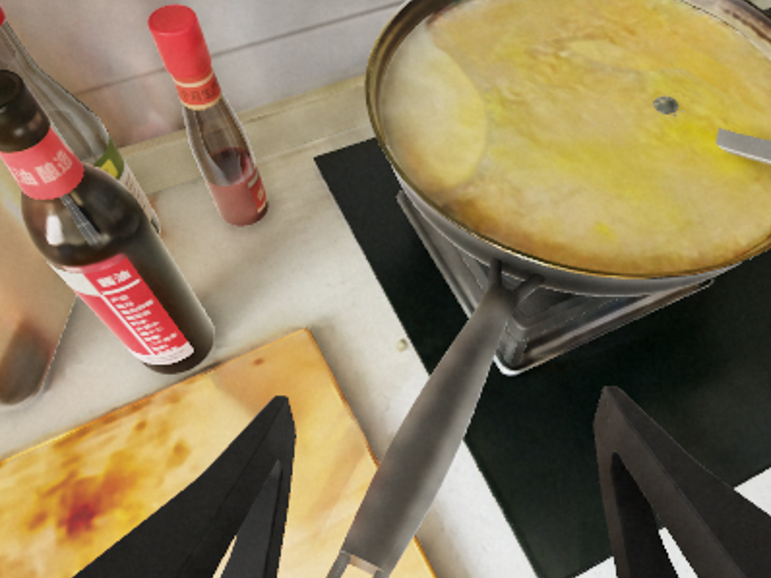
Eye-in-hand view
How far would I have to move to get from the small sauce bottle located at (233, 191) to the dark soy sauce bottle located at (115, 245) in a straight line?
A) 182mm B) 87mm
A)
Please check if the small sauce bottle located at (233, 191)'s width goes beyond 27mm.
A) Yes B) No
A)
